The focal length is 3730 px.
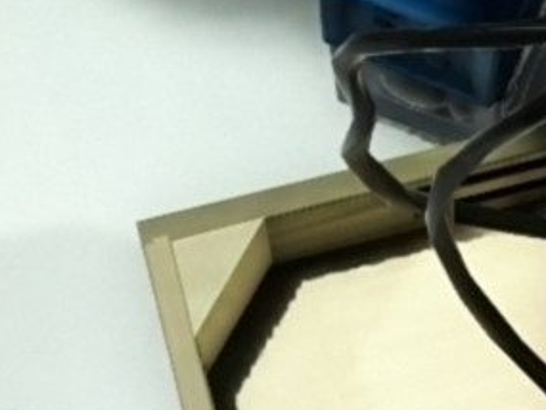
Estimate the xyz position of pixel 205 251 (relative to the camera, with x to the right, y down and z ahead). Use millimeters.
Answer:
(-19, 13, 1067)

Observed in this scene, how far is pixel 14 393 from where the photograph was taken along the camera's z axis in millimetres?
1112

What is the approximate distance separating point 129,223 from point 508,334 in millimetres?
269

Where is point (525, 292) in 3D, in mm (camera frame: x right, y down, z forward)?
(75, 26, 1109)

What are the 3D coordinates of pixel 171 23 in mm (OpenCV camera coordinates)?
(-31, -56, 1144)

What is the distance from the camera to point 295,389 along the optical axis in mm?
1104

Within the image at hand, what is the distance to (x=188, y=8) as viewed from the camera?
114.5 centimetres

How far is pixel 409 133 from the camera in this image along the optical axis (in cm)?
113.0

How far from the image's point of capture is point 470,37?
721 millimetres

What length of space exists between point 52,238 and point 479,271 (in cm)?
12.9

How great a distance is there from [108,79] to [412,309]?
0.391 feet

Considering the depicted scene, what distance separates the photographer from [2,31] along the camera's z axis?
3.759 ft

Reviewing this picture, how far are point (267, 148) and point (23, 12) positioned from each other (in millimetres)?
87

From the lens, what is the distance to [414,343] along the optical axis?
1.106 metres

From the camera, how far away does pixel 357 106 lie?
0.783 meters

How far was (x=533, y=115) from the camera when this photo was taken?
75.6 cm

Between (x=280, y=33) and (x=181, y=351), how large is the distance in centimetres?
12.9
